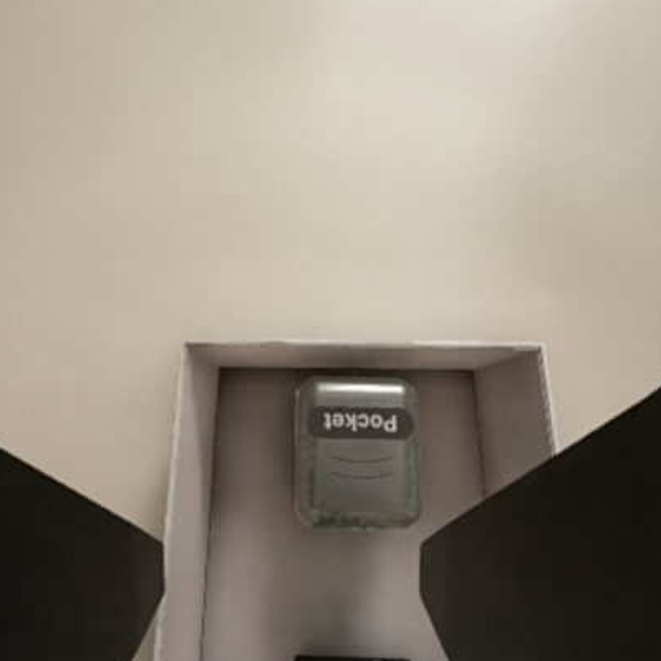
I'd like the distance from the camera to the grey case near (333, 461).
11.1 cm
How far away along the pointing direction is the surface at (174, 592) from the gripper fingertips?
2.6 cm
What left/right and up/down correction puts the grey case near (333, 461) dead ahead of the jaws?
Right 1.2 cm, up 1.0 cm
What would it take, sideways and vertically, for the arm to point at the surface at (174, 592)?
Left 3.5 cm, down 2.6 cm
